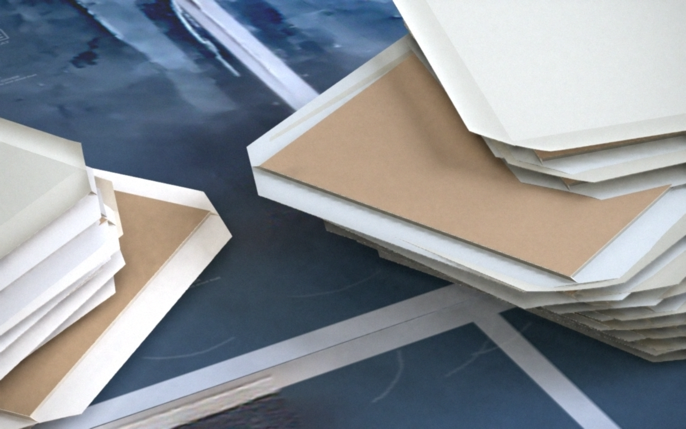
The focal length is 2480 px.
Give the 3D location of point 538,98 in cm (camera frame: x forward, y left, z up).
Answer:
(124.7, -9.8, 5.8)

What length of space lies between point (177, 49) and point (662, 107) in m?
0.31

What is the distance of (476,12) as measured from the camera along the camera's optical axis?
4.353ft

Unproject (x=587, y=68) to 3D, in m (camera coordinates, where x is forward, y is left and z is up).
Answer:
(1.272, -0.125, 0.075)

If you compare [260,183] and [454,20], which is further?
[454,20]

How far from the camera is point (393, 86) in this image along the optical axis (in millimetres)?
1285

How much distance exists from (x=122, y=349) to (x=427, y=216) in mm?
159

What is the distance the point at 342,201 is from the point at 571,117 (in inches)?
4.94

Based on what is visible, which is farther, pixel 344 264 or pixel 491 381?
pixel 344 264

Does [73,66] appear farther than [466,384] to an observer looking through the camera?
Yes

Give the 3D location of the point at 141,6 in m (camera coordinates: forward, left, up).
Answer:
(1.450, 0.117, 0.122)

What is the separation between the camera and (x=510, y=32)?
4.287ft

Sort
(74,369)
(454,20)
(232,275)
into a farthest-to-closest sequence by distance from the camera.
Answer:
(454,20) > (232,275) > (74,369)

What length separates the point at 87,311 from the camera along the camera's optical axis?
1.15 metres

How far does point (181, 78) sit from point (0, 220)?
239 millimetres

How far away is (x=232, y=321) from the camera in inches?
46.34

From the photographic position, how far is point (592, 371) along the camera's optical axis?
113.4 centimetres

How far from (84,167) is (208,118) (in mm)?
150

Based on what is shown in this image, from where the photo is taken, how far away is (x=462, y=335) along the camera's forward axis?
1161 millimetres

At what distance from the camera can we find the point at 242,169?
129.3 centimetres

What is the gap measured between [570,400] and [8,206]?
0.920ft

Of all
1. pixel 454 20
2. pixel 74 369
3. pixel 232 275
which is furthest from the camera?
pixel 454 20

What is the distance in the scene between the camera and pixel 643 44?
1291mm
